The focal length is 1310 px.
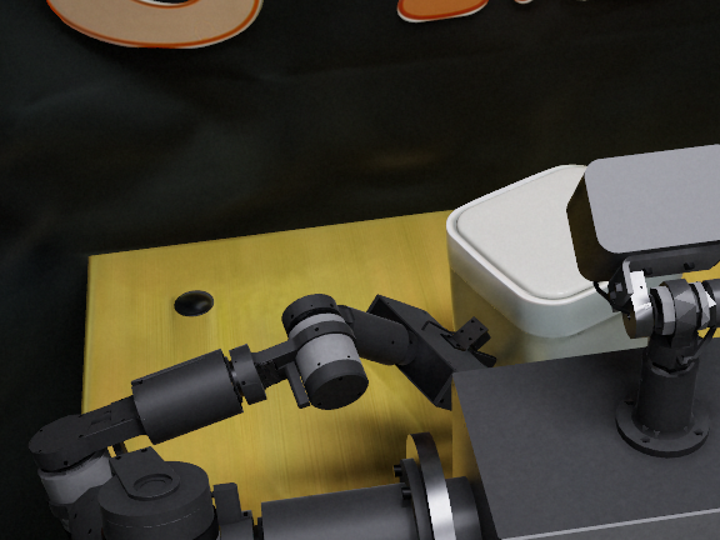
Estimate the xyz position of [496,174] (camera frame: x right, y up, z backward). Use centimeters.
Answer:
(20.7, 14.4, -197.8)

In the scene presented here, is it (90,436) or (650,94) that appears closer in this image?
(90,436)

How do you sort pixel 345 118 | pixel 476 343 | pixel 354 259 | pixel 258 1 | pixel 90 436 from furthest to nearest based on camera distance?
1. pixel 354 259
2. pixel 345 118
3. pixel 258 1
4. pixel 476 343
5. pixel 90 436

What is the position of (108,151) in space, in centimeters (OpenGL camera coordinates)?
(-35.5, 16.7, -184.0)

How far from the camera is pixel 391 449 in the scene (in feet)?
5.447

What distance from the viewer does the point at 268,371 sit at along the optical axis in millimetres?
1263

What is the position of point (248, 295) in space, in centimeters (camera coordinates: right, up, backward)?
(-16.4, -3.8, -191.2)

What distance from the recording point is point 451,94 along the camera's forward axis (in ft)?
6.022

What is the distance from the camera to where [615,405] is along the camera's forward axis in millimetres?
994

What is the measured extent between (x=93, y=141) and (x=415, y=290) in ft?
1.657

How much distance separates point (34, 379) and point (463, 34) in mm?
906

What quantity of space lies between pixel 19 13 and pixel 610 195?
1.006 meters

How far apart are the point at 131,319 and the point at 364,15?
0.561 meters

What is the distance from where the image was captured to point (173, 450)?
66.08 inches

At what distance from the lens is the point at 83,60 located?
1.720 m

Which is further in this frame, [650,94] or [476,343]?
[650,94]

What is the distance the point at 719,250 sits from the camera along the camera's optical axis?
895mm

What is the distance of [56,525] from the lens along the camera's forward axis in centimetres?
224.7

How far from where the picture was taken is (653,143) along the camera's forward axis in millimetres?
1975

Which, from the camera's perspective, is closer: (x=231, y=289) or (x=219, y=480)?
(x=219, y=480)

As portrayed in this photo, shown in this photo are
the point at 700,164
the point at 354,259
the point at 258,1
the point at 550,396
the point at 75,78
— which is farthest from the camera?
the point at 354,259

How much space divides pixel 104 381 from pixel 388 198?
1.729 feet

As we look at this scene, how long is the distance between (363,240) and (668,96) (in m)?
0.497
